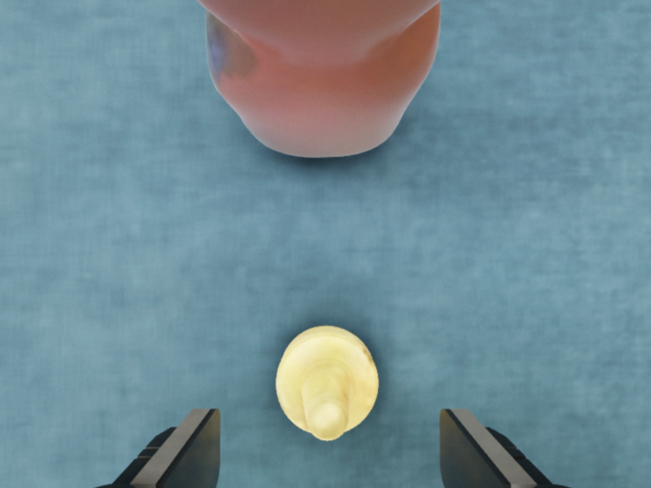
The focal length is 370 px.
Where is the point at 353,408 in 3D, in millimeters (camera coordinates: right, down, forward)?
(11, 65, 148)

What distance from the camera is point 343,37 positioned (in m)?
0.069

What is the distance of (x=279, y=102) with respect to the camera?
0.324 ft

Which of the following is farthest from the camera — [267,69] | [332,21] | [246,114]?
[246,114]

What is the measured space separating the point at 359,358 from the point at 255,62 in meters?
0.113

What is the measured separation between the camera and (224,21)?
0.070 meters

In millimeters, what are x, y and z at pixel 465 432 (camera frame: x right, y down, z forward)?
(34, 46, 91)

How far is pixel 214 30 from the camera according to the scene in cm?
9.0

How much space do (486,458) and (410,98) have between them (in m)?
0.095

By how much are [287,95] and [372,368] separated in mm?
108

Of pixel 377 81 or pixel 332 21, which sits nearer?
pixel 332 21

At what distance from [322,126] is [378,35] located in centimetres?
4.8

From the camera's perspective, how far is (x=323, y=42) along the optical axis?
71mm

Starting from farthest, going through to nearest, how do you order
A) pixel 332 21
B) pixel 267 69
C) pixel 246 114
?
pixel 246 114
pixel 267 69
pixel 332 21

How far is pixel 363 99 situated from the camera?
0.098m

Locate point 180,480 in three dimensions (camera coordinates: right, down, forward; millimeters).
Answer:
(-31, 50, 79)

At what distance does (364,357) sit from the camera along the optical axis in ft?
0.492

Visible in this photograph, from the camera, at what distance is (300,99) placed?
96 millimetres

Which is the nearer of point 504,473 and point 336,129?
point 504,473

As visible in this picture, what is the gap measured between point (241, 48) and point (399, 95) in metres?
0.043

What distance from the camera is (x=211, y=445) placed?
10.0cm

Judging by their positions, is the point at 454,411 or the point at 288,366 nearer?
the point at 454,411
